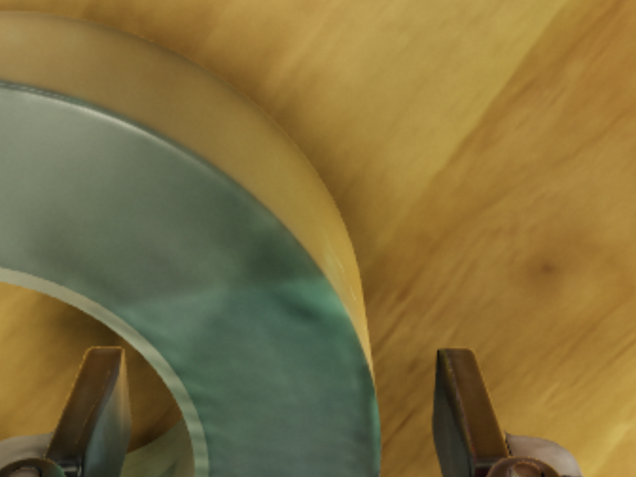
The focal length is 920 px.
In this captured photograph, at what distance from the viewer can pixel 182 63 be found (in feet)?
0.564

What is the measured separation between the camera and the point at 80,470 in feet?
0.495

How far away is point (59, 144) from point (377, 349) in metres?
0.097

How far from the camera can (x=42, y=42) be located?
0.154m

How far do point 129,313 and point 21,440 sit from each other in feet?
0.107

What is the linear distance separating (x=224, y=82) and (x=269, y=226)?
4.6 cm

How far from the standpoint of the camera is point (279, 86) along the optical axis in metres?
0.182

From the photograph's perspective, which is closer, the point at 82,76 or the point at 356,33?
the point at 82,76

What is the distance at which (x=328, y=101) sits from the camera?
7.21 inches

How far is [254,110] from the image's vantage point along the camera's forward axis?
17.7cm

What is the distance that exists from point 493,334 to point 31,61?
11.6 centimetres

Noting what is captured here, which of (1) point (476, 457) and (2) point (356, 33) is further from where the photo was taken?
(2) point (356, 33)

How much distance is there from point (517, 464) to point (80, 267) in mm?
75

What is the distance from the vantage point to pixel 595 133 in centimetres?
18.7

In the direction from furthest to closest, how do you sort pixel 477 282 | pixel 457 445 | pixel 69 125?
pixel 477 282
pixel 457 445
pixel 69 125

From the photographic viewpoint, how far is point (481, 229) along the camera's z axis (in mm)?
196

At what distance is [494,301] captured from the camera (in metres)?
0.203

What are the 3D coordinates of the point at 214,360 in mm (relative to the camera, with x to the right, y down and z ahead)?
(-17, 20, 153)

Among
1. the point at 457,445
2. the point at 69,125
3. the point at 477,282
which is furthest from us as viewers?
the point at 477,282

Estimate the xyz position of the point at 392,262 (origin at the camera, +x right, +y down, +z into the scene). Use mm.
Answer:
(16, 5, 199)

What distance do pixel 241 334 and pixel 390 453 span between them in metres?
0.084

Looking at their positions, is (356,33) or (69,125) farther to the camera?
(356,33)

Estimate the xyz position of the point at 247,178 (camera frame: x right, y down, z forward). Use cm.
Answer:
(-1.1, -0.9, 14.5)
